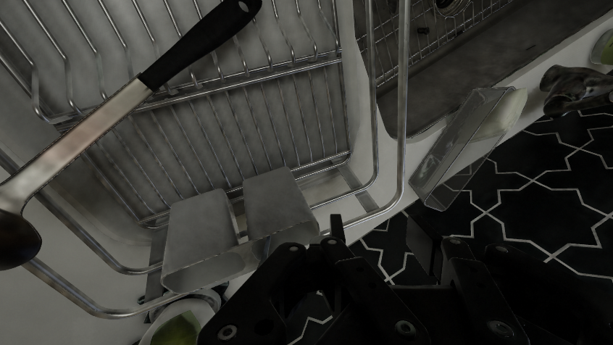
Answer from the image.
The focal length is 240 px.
Prompt: From where this photo was taken, how far away is the utensil holder at [207, 246]?
Response: approx. 24 centimetres

Prompt: What distance is the metal dish rack at [401, 88] from the camera at?
Response: approx. 21 centimetres

Prompt: please estimate depth for the point at [472, 341]
Response: approx. 6 centimetres

Prompt: What's the depth to the point at [63, 8]?
Response: approx. 22 centimetres

Prompt: Estimate how far from the lens the transparent sponge caddy at [460, 159] is.
Response: approx. 43 centimetres

Prompt: From where this photo was taken, how far away is the sink faucet at [586, 86]?
Response: approx. 38 centimetres

Prompt: Which one's further back, the point at [66, 61] or the point at [298, 287]?
Response: the point at [66, 61]

Prompt: Looking at this photo, what's the depth of the point at [81, 172]?
Response: approx. 29 centimetres

